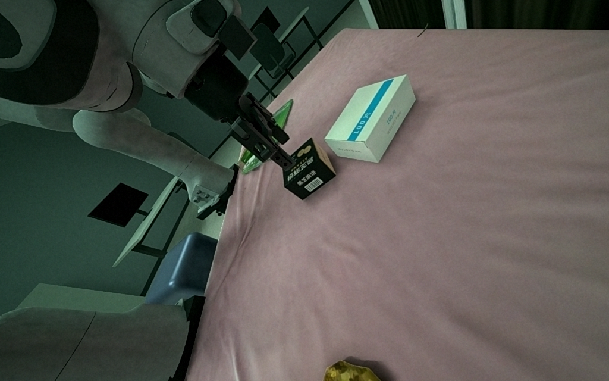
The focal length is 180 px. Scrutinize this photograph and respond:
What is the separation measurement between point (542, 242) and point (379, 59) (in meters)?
0.474

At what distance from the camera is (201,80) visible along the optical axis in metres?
0.201

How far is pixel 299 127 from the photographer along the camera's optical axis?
55.1 cm

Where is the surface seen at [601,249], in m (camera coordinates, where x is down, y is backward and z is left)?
(0.038, -0.114, -0.193)

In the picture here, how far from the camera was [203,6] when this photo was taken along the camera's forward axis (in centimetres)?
16.7

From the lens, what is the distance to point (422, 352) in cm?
14.2

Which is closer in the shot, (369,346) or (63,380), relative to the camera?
(369,346)

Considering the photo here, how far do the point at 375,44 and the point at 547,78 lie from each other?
432mm

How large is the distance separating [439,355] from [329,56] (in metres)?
0.910

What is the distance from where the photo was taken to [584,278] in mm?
113

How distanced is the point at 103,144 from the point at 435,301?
70.0 cm

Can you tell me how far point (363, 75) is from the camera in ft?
1.470

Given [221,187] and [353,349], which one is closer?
[353,349]

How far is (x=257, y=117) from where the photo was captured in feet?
0.807

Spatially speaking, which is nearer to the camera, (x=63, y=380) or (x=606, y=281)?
(x=606, y=281)

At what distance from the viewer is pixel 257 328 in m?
0.261

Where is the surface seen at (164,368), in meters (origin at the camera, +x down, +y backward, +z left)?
(0.298, -0.295, 0.234)
